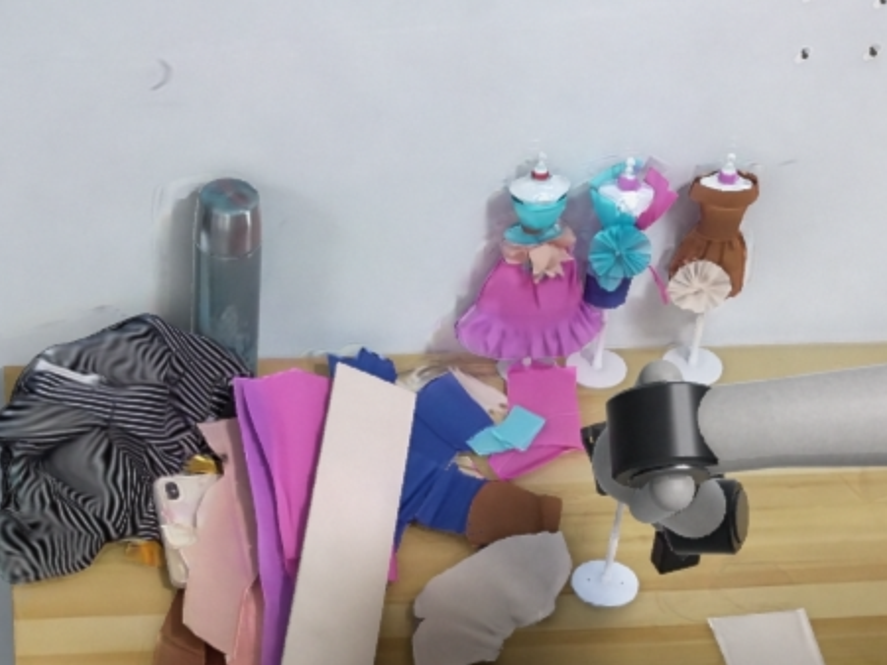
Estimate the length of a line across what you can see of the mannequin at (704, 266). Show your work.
Actual span ≈ 7.6 cm
Endpoints: (672, 260), (745, 274)
Apparent span = sqrt((745 - 672)^2 + (274 - 260)^2) = 74 px
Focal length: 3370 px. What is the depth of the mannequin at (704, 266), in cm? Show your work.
Depth = focal length * actual span / apparent span = 3370 * 7.6 / 74 = 346.1 cm
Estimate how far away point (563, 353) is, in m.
3.375
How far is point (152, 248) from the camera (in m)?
3.306
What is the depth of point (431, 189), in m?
3.312
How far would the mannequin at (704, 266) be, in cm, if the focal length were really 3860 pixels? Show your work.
Depth = focal length * actual span / apparent span = 3860 * 7.6 / 74 = 396.4 cm
